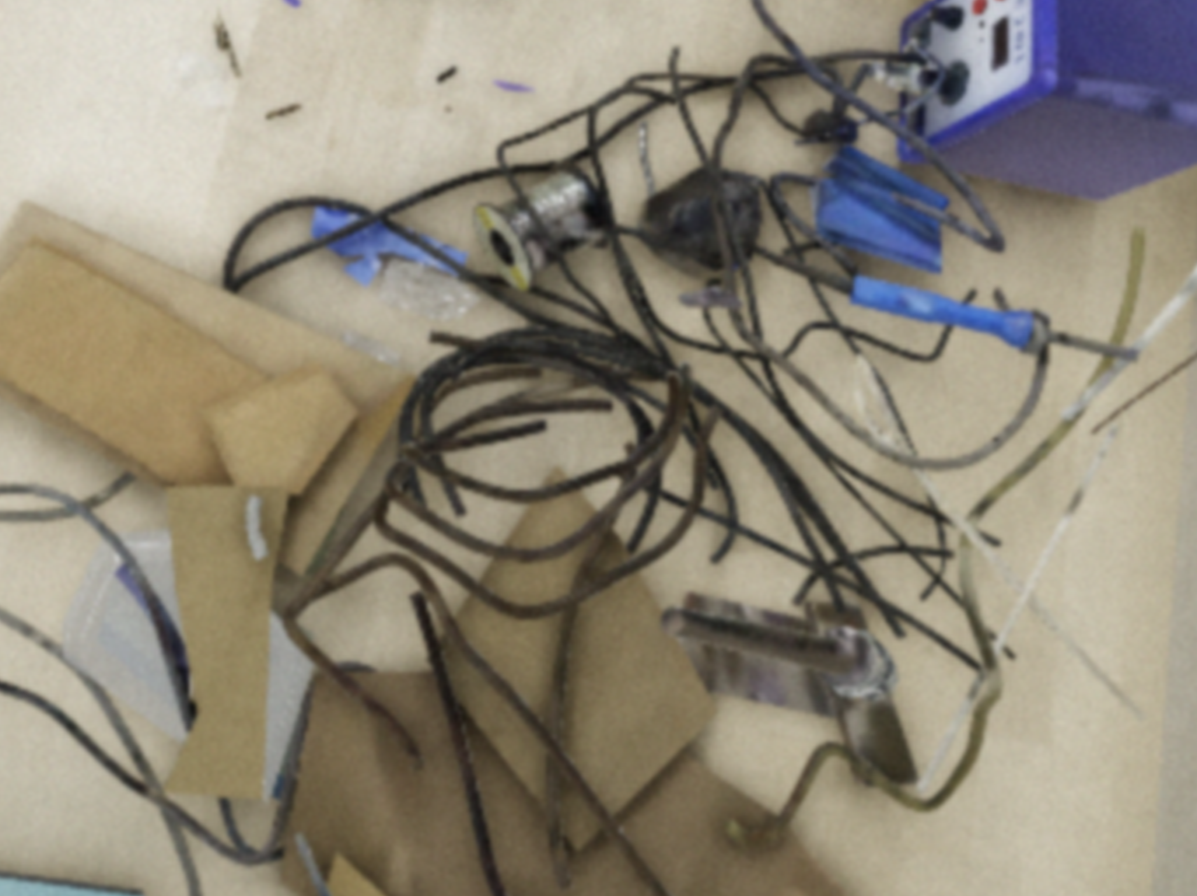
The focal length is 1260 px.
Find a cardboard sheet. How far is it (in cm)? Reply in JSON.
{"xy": [236, 621], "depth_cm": 58.7}
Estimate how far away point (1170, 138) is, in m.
0.704
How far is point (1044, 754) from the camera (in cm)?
73.5
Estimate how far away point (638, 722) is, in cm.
65.3
